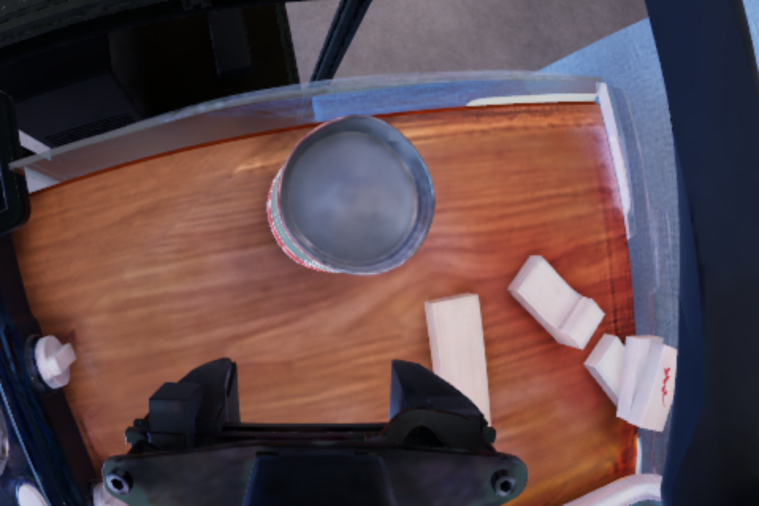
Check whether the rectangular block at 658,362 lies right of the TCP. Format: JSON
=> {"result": true}
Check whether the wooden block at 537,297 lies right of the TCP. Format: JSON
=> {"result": true}
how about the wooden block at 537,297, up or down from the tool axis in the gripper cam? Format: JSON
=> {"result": "up"}
